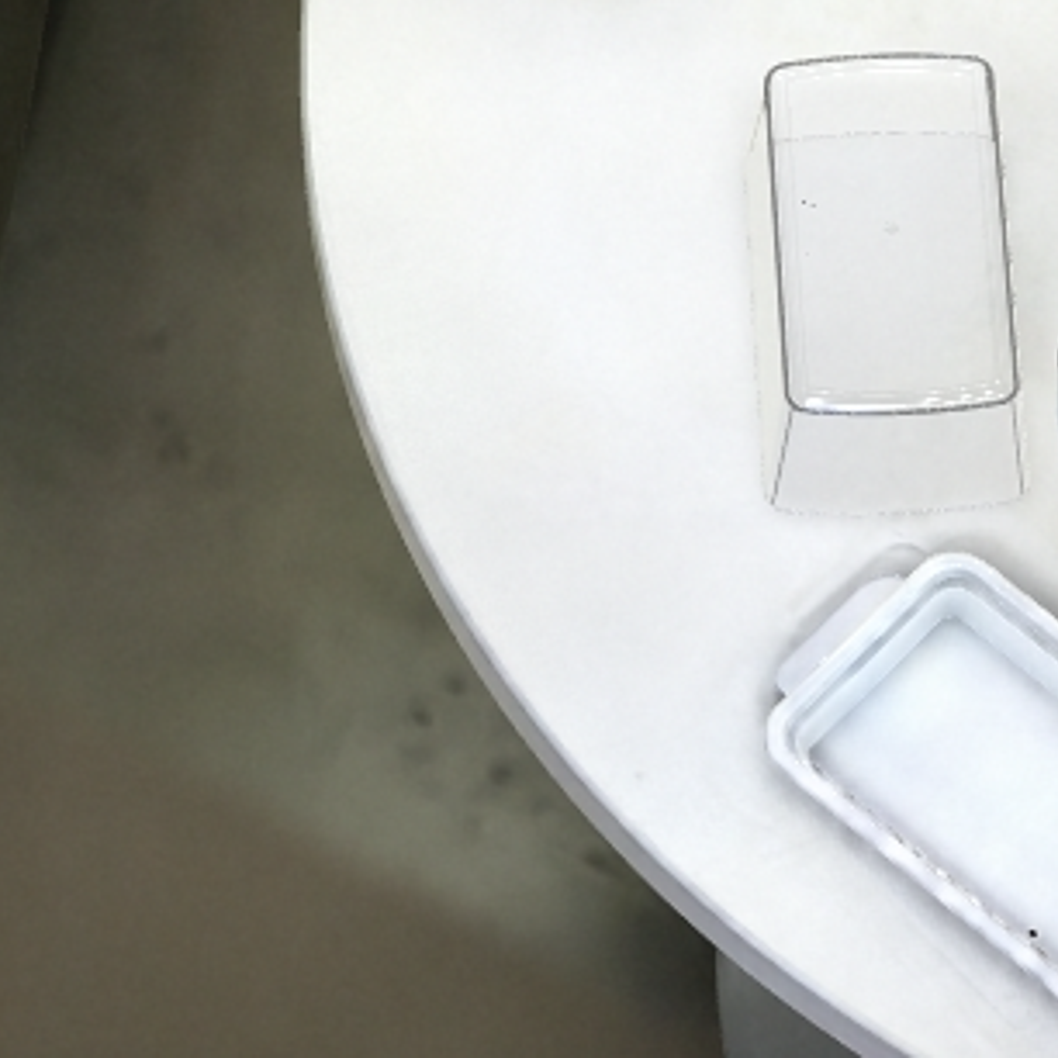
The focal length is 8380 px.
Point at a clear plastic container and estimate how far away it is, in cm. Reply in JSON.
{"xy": [855, 420], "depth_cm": 272.0}
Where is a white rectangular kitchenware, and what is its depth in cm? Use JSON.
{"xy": [931, 675], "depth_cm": 273.7}
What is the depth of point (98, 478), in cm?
359.4
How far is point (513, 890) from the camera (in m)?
3.503
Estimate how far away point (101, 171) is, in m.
3.670
